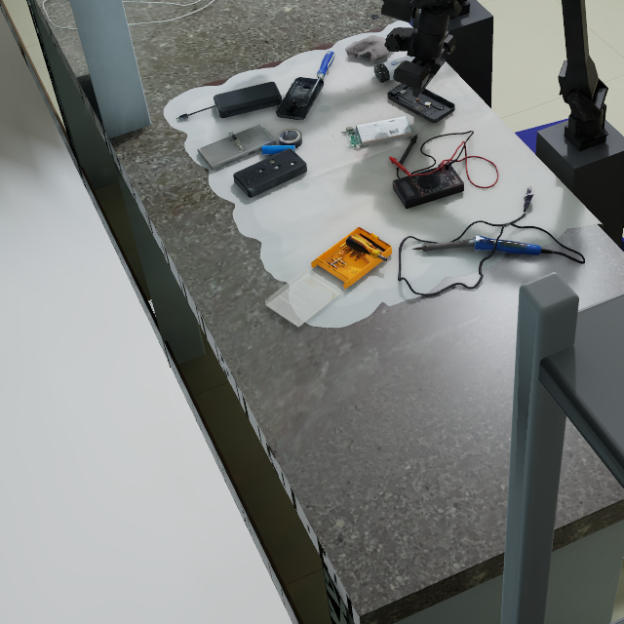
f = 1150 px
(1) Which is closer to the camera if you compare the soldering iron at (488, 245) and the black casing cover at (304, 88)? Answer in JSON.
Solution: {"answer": "soldering iron"}
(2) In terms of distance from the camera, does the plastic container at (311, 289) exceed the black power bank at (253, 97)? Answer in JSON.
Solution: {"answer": false}
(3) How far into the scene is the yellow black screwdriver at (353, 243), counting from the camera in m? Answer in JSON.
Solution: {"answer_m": 2.14}
